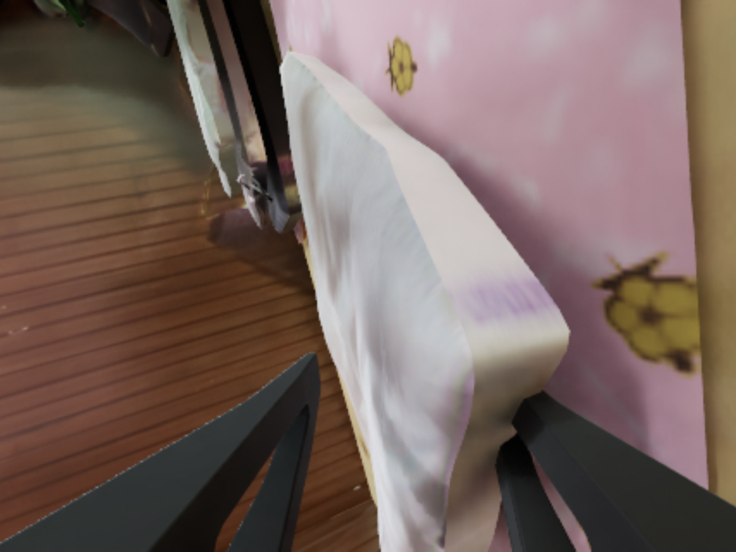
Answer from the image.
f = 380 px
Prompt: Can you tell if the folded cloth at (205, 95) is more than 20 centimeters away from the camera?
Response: Yes

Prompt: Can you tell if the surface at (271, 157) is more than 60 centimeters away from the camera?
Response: No

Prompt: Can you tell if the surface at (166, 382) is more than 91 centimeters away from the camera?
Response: No

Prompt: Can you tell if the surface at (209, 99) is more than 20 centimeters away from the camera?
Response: Yes

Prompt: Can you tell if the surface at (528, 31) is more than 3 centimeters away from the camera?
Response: Yes

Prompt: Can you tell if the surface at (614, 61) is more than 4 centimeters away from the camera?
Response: Yes

